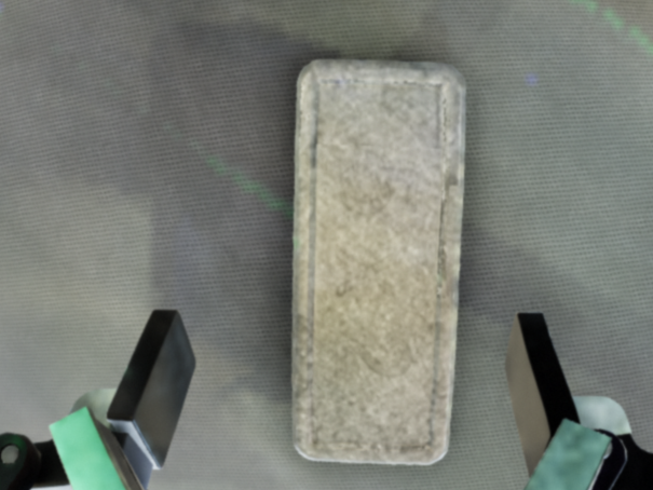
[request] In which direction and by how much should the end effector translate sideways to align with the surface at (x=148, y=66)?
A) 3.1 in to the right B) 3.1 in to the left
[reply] B)
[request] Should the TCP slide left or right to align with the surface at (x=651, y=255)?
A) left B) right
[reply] B)
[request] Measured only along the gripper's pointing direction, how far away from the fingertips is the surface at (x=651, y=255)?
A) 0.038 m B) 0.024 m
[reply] A)
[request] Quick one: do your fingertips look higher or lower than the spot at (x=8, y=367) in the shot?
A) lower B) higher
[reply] B)
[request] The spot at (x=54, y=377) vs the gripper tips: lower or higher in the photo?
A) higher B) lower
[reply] B)
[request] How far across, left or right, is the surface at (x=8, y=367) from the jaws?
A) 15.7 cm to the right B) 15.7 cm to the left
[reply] B)
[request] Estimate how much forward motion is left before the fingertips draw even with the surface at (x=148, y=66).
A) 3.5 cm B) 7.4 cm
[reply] B)
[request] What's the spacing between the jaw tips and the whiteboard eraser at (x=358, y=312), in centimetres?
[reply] 1.5 cm.
